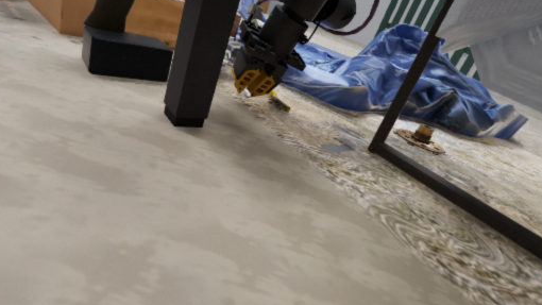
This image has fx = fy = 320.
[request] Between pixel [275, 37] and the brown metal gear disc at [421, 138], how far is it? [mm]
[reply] 386 mm.
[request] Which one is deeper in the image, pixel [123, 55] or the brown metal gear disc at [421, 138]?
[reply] The brown metal gear disc at [421, 138].
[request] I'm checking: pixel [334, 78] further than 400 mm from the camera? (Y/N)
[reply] Y.
